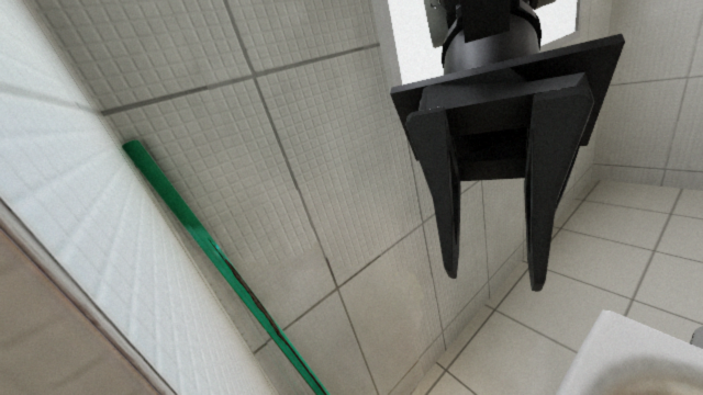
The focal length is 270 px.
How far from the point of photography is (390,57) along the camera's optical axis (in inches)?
24.49

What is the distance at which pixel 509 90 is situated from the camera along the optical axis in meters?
0.125

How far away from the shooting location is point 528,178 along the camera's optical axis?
0.459 feet

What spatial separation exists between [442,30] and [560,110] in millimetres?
152

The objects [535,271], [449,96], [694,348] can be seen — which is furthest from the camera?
[694,348]

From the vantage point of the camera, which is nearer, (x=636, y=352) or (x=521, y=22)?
(x=521, y=22)

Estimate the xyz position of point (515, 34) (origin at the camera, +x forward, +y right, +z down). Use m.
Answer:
(0.150, 0.093, -0.092)

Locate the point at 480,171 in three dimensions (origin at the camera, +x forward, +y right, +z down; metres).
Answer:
(0.168, 0.081, -0.016)

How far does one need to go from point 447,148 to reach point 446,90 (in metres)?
0.037

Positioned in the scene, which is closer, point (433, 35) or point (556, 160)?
point (556, 160)

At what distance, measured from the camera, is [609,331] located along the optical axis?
0.716 ft

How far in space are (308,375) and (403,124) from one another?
57.3 cm

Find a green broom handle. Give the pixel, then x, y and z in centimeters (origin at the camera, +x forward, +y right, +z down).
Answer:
(196, 234), at (42.9, -25.0, 5.9)

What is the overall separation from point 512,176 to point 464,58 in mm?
76

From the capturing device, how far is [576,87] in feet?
0.354

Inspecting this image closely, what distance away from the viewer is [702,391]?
184 mm

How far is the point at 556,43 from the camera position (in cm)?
111.4

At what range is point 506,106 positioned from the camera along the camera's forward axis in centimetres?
12.4
